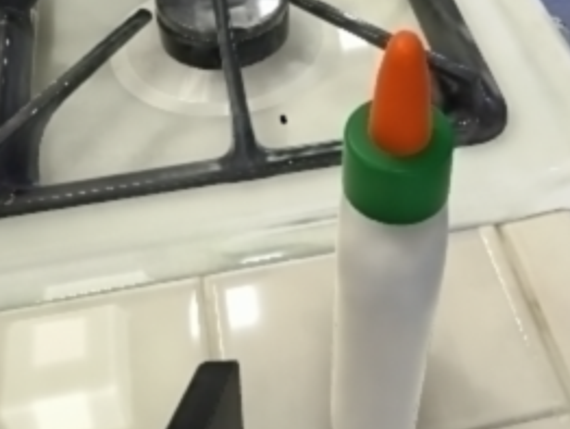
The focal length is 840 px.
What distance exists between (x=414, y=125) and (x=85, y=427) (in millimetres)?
159

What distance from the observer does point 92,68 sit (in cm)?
37.3

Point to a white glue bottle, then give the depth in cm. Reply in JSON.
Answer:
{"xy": [370, 260], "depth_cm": 19.3}

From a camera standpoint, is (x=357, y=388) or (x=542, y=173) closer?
(x=357, y=388)

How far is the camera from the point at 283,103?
0.424 metres

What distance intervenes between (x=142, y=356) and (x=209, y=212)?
0.227 feet

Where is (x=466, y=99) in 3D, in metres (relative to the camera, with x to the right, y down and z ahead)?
(0.079, -0.050, 0.357)

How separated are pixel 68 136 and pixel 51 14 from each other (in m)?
0.100

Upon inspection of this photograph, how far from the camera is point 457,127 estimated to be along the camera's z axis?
358 mm

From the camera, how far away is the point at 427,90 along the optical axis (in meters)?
0.178

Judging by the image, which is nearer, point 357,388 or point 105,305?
point 357,388

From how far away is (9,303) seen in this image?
0.318 meters

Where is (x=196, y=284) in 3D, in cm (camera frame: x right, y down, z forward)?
(-3.1, 2.4, 31.5)

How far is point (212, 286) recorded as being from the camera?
31.4cm

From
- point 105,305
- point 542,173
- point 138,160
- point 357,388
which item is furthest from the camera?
point 138,160

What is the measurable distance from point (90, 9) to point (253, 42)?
0.369 feet

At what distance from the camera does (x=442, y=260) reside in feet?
0.653

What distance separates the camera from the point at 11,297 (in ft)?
1.050
